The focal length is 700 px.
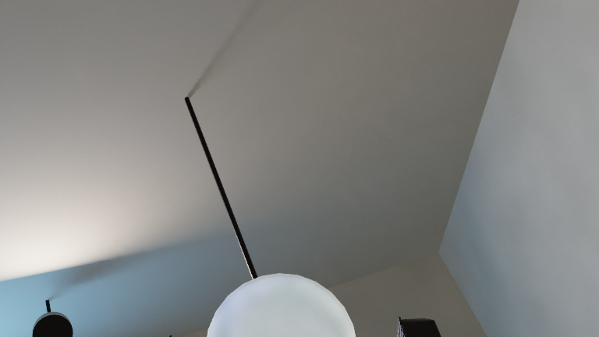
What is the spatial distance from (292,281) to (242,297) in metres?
0.013

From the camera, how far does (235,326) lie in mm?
170

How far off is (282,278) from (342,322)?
19 millimetres

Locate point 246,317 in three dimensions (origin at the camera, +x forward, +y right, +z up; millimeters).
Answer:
(171, -13, -36)

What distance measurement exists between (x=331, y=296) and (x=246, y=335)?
2.3 cm

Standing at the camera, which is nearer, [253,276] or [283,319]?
[283,319]

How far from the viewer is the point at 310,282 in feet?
0.579

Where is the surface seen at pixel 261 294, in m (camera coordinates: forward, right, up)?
(0.174, -0.009, -0.031)

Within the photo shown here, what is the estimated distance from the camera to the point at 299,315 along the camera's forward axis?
0.171m

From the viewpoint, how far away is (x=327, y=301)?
17.3cm

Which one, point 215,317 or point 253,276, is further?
point 253,276

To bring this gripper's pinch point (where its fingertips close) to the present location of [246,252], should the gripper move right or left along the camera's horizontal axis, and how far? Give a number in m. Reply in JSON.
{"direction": "left", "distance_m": 0.148}

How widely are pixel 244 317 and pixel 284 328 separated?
10 mm

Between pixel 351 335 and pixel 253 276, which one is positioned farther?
pixel 253 276

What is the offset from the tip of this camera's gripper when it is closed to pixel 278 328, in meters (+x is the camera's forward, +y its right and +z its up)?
(-0.005, -0.002, 0.007)

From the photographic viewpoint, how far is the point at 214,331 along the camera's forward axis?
16.9 cm

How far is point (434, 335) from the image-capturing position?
0.539 feet

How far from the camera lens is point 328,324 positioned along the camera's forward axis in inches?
6.71

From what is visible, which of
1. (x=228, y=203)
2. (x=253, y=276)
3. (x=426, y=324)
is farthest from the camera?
(x=228, y=203)

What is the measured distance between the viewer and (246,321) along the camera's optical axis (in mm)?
170

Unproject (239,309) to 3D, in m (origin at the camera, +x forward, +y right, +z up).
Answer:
(0.172, -0.015, -0.035)

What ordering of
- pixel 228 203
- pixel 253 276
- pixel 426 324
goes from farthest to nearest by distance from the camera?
1. pixel 228 203
2. pixel 253 276
3. pixel 426 324

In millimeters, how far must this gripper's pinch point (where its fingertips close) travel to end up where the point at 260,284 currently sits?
18

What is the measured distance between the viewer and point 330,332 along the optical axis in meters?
0.169

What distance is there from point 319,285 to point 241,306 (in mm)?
20

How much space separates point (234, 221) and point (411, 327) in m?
1.917
